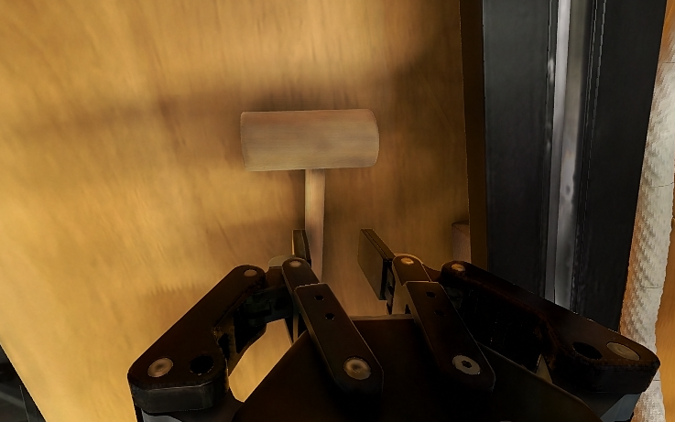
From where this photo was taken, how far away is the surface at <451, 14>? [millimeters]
Around 164 millimeters.
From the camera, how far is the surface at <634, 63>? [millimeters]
Around 132 millimeters.
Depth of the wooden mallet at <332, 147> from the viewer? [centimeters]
Around 13.7 centimeters.
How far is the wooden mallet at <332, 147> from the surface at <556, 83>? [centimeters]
Around 9.2 centimeters.
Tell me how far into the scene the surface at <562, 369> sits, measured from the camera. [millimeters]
Around 91 millimeters.
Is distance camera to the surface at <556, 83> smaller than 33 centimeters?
Yes.
